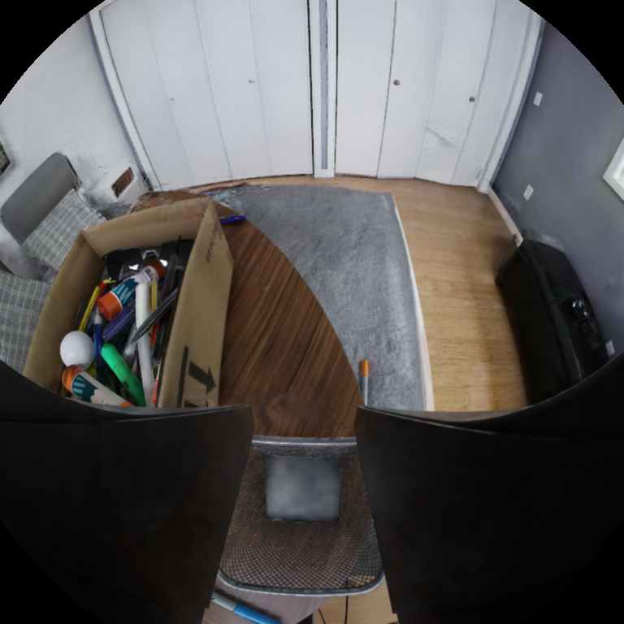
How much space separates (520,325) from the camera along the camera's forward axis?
1.199m

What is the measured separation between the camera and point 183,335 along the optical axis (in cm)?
17.7

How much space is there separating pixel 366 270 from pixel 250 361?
752 millimetres

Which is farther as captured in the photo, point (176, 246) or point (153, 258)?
point (153, 258)

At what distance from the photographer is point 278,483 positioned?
198mm

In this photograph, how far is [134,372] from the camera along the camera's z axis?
0.211 m

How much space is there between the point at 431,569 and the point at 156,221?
13.02 inches

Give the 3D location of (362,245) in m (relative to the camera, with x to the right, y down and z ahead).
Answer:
(0.204, -0.266, 0.999)

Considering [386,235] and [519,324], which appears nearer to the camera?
[386,235]

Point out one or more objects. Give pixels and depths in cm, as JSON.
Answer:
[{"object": "mesh pen holder", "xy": [314, 487], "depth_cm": 19.6}, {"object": "dark grey pointed rod", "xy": [139, 332], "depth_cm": 18.0}, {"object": "dark ballpoint pen", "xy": [175, 256], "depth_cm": 23.9}, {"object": "sunglasses", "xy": [134, 257], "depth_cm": 24.1}, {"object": "glue stick", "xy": [74, 374], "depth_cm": 16.5}, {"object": "green highlighter", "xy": [108, 352], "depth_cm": 20.1}]

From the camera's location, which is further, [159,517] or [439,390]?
[439,390]

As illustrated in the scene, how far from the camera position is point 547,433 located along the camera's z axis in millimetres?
13

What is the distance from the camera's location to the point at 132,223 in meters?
0.240

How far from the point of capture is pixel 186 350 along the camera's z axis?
180 millimetres

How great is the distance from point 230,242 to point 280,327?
0.155 meters

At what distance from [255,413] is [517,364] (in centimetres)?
160.4

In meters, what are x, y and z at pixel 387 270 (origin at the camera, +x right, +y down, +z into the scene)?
(0.292, -0.161, 0.952)

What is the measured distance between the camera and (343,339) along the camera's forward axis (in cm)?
79.2
